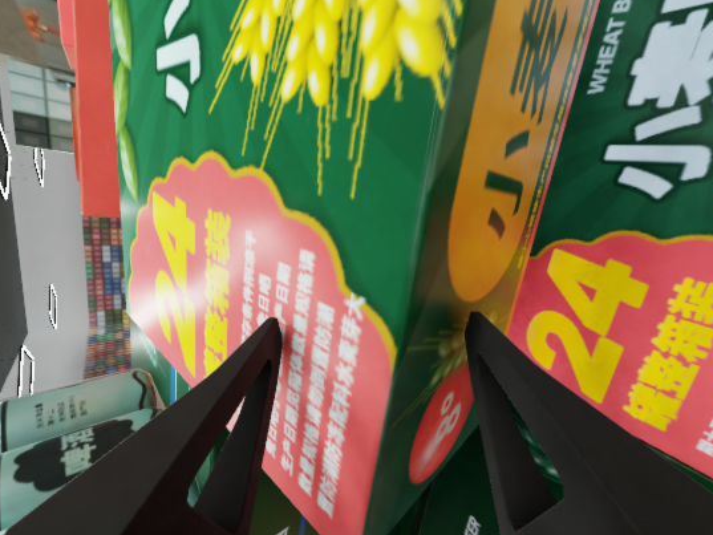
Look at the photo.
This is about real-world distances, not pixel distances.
The Euclidean distance from the spot at (347, 254) to the spot at (256, 461) measures 7.3 cm.
The Euclidean distance from the spot at (209, 32) to the spot at (595, 433) measures 19.0 cm.
The Euclidean distance from the spot at (173, 256) to the spot at (175, 157) measures 5.7 cm.
